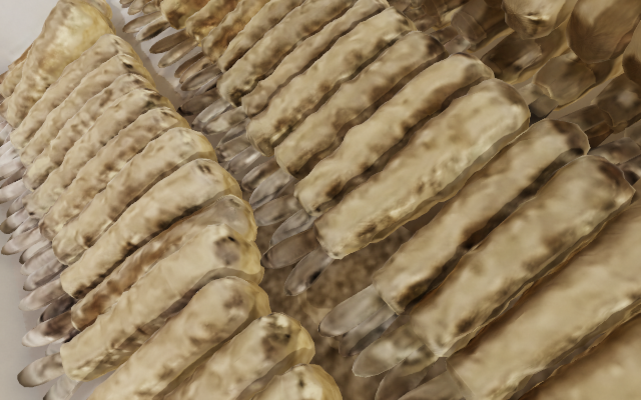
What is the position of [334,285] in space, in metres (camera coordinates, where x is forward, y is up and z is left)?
(0.123, -0.027, -0.004)

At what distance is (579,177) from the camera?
0.09 m

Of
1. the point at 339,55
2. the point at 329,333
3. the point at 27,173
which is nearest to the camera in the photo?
the point at 329,333

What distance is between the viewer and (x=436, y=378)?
0.10 meters

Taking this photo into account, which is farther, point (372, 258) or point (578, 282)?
point (372, 258)

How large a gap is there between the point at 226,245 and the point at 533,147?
0.288ft

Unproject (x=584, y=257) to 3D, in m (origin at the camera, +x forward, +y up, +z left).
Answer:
(0.088, -0.013, -0.061)

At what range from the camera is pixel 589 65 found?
0.367 ft

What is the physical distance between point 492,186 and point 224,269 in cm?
7.7

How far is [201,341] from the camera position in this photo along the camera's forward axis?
102 mm

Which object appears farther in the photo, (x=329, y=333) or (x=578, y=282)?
(x=329, y=333)

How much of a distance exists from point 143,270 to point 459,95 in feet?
0.37

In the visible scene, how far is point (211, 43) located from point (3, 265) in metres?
0.13

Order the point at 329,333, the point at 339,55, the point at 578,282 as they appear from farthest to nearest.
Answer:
the point at 339,55
the point at 329,333
the point at 578,282

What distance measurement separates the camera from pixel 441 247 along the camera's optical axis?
10.2cm

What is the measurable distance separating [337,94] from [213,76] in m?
0.07

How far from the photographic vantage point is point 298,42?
15.6cm

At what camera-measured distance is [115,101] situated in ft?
0.52

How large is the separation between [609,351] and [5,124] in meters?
0.27

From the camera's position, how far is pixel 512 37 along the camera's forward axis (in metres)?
0.12

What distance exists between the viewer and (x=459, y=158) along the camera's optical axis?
107 mm

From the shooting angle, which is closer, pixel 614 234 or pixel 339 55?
pixel 614 234

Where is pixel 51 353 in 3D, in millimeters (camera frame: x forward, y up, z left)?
(135, -54, 94)
